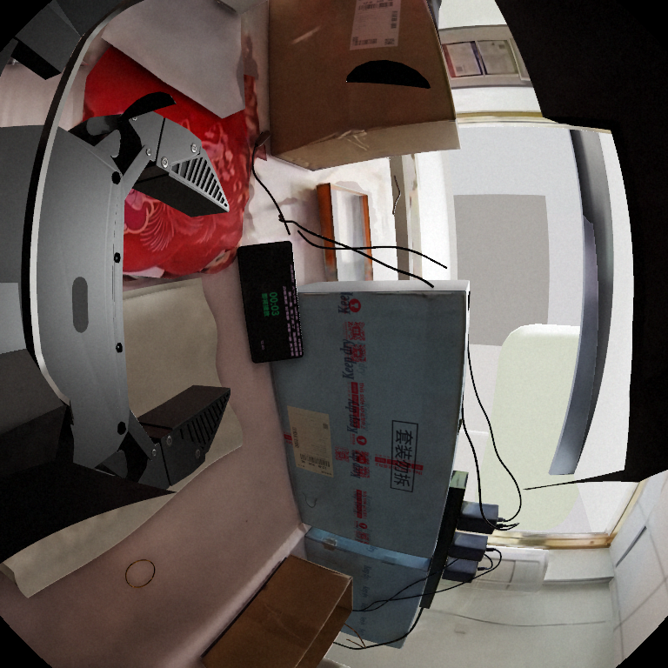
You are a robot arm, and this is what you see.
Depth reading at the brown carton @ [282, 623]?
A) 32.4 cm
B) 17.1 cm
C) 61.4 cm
A) 32.4 cm
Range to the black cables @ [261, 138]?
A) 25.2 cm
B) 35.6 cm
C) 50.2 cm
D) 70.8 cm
B) 35.6 cm
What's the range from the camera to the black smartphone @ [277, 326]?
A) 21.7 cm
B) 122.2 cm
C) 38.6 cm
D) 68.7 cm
C) 38.6 cm
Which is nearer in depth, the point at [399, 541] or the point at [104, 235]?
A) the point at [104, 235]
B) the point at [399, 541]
A) the point at [104, 235]
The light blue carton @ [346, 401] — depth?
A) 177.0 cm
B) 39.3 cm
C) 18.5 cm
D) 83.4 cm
B) 39.3 cm
